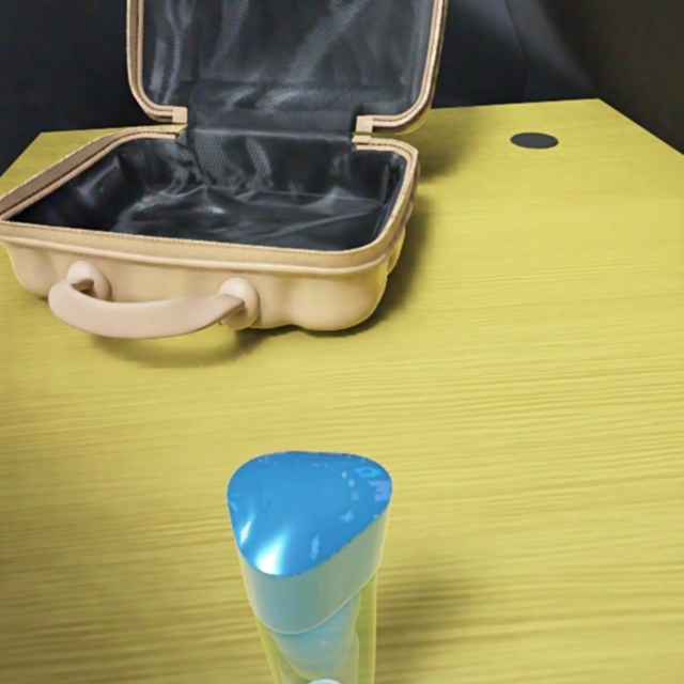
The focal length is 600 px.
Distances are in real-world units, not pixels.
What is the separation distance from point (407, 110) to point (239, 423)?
0.356m

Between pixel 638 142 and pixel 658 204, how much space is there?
0.577ft

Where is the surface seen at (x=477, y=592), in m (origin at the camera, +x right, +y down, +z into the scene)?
(0.062, 0.116, 0.277)

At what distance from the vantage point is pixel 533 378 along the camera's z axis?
392 millimetres

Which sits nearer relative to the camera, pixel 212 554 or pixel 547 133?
pixel 212 554

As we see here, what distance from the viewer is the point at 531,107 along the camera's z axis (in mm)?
842

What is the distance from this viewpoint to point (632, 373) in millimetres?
393

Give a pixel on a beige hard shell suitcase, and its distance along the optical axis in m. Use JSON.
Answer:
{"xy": [153, 243], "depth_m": 0.411}

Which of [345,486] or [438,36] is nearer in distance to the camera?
[345,486]

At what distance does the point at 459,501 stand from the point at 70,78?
0.982 meters

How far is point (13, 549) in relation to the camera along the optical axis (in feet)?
0.993

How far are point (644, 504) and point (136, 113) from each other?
3.233 ft

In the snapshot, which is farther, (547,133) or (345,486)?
(547,133)

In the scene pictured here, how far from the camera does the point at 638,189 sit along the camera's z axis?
0.616 meters

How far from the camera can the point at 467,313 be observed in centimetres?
45.2

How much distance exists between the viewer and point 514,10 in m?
0.966

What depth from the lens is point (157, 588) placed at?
28.4cm

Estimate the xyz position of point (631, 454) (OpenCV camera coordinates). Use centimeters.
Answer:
(16.3, 6.4, 33.9)
